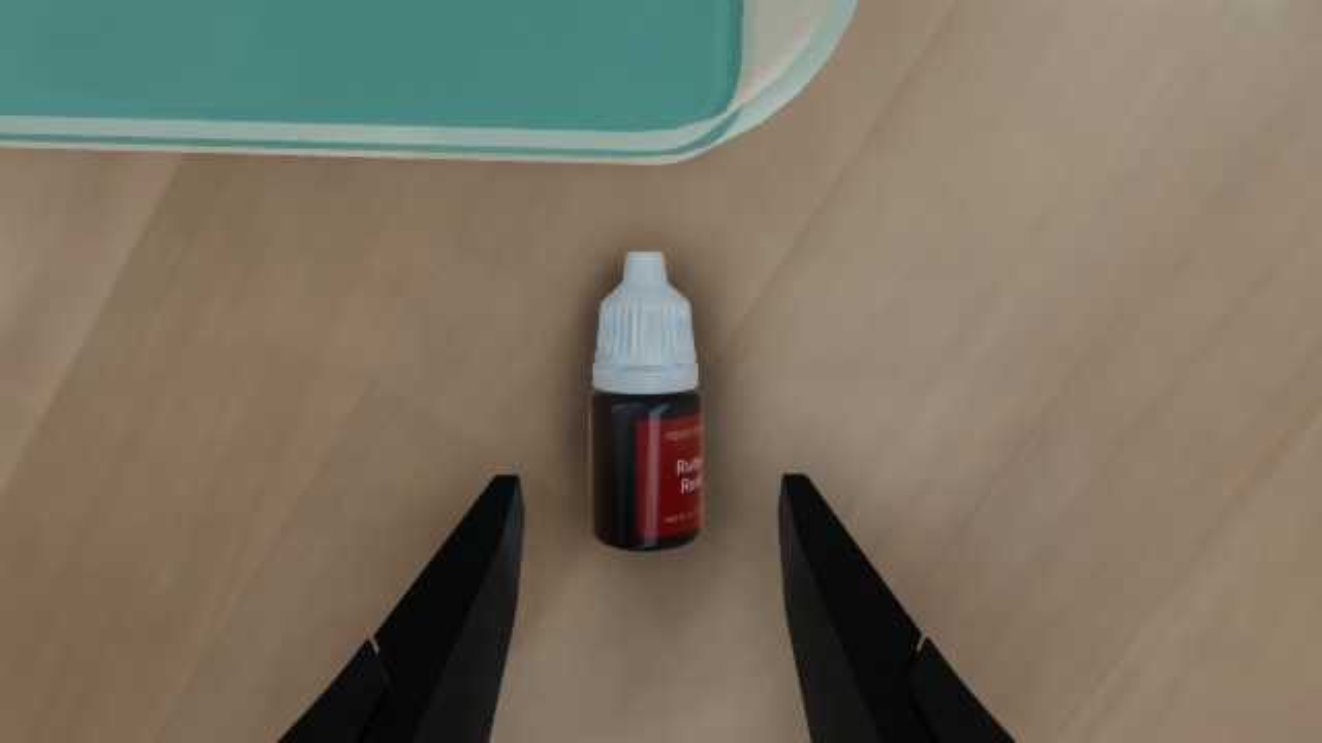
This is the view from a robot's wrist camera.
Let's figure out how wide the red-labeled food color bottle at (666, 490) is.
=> To fit around the red-labeled food color bottle at (666, 490), the fingers should spread 1.8 cm.
